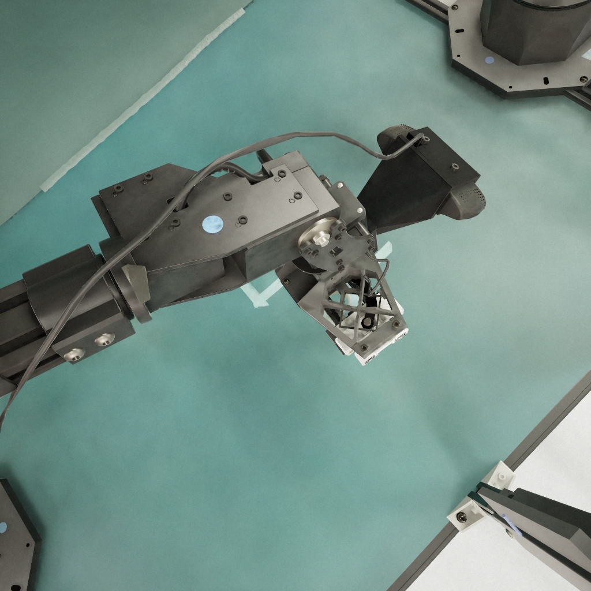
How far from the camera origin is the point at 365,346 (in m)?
0.33

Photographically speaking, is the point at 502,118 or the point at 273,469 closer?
the point at 273,469

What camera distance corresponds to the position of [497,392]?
1.534ft

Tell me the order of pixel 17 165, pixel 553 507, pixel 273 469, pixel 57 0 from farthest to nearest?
pixel 17 165
pixel 57 0
pixel 273 469
pixel 553 507

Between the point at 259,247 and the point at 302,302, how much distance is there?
12.0cm

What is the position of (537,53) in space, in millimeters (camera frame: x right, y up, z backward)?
(285, 284, -532)

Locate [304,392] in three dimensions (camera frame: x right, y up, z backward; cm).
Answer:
(1.0, -10.8, -50.0)

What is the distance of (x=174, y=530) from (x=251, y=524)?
0.278ft

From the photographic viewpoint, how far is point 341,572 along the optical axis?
44.3 centimetres

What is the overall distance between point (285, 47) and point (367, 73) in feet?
0.43

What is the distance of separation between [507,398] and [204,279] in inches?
14.50

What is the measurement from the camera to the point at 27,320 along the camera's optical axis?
0.20m

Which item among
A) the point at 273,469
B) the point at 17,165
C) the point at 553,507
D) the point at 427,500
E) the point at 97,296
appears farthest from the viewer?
the point at 17,165

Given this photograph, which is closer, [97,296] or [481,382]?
[97,296]

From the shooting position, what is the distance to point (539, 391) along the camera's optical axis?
461mm

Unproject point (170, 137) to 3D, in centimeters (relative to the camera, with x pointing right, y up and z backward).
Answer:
(-17.6, 22.3, -63.5)

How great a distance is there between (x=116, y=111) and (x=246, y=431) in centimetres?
49.2

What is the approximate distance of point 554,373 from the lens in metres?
0.46

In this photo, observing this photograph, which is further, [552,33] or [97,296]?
[552,33]

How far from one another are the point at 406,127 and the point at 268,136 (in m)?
0.31

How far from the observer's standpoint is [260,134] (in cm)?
61.1

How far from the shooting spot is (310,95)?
616 millimetres

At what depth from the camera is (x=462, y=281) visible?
50.7 cm
